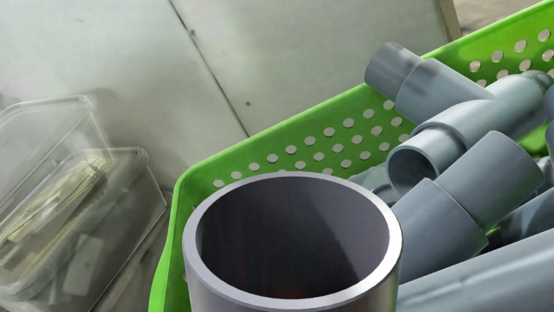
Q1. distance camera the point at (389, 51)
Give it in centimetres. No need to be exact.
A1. 32 centimeters.

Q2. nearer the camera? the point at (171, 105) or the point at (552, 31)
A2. The point at (552, 31).

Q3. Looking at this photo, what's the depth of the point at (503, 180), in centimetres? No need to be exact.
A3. 21 centimeters.

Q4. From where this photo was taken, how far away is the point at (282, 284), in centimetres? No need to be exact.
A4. 10 centimeters.

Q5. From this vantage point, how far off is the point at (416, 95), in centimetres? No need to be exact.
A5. 30 centimeters.

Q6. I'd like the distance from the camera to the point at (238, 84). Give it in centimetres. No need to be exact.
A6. 44 centimeters.

